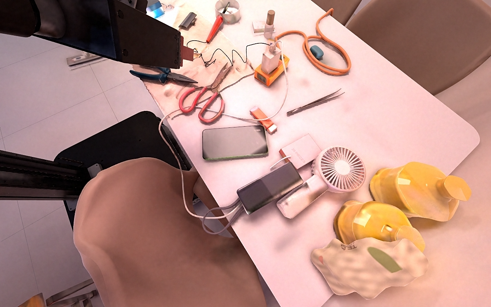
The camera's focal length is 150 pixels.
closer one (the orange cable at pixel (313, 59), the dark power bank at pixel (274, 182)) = The dark power bank
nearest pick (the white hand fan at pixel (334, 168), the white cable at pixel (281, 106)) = The white hand fan
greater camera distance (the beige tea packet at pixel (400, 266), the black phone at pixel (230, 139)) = The black phone
